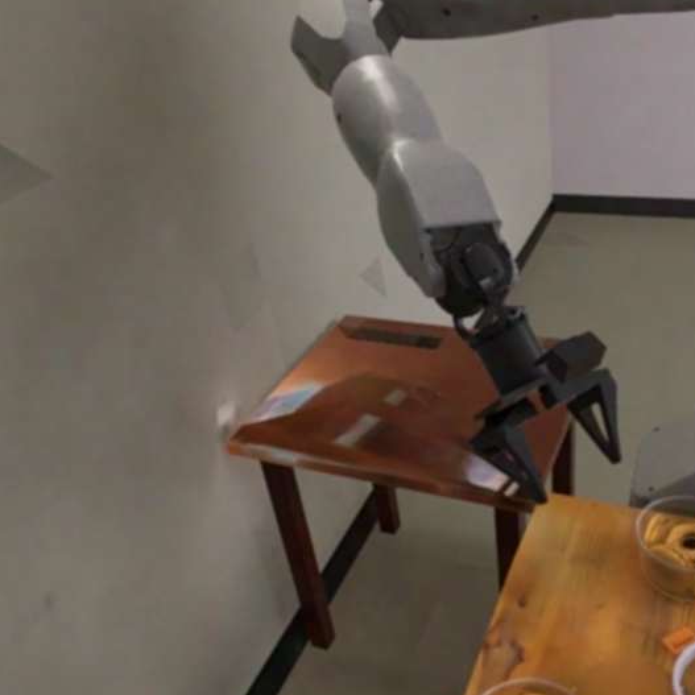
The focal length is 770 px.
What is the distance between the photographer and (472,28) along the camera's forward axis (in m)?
0.935

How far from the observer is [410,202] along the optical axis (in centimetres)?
74.2

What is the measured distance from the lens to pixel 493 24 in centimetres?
91.3

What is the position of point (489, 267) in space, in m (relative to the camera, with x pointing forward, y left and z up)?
(0.702, -0.133, 0.072)

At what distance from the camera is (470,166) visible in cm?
78.1

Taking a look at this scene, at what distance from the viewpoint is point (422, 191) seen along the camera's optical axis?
748 mm

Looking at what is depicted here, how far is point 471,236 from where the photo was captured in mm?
719

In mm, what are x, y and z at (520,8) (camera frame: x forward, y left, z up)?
(883, -200, 383)

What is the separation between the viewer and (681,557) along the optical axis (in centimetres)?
80.3

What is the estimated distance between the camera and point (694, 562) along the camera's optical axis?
2.632 feet

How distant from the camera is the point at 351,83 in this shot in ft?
2.864
